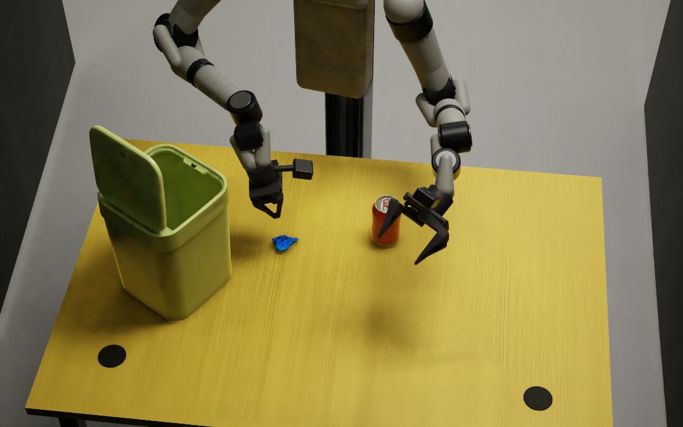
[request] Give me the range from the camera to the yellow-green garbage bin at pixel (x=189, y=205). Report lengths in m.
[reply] 2.58 meters
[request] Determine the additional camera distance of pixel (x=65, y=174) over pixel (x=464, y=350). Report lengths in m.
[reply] 1.41 meters
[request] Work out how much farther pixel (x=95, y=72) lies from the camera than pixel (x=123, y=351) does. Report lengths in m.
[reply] 1.76 meters
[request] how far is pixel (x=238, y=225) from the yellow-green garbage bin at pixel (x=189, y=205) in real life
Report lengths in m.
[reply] 0.17 meters
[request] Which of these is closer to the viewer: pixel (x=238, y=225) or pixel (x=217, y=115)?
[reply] pixel (x=238, y=225)
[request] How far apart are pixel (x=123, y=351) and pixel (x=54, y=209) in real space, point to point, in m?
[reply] 1.42 meters
